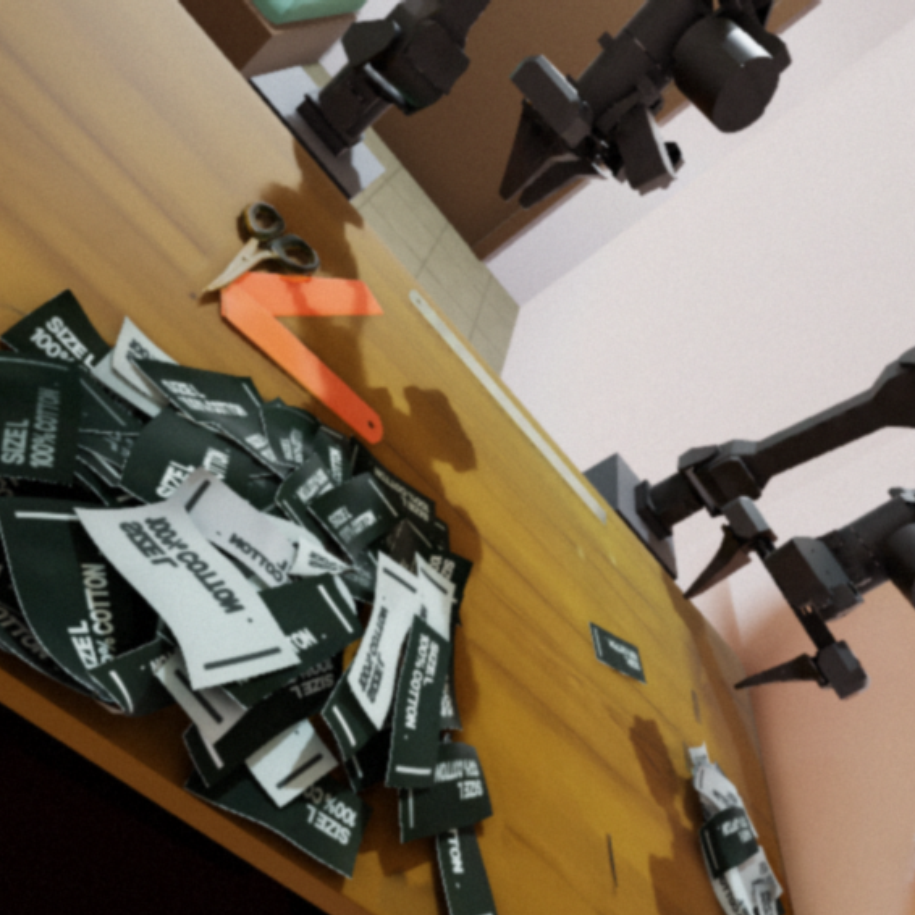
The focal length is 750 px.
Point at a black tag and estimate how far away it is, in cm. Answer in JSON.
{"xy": [607, 653], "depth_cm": 70.9}
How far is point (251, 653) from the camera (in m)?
0.33
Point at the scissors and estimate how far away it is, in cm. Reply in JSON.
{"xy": [243, 264], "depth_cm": 53.6}
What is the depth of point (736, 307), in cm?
194.2
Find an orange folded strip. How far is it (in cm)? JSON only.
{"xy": [244, 312], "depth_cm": 51.8}
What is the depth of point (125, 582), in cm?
31.9
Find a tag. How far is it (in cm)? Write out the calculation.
Pixel: (210, 600)
Edges: (135, 507), (249, 677)
Size in pixels = sqrt((249 - 135)^2 + (677 - 507)^2) = 205 px
Real size: about 9.2 cm
Depth = focal length * real size / size in pixels = 750 * 9.2 / 205 = 33.7 cm
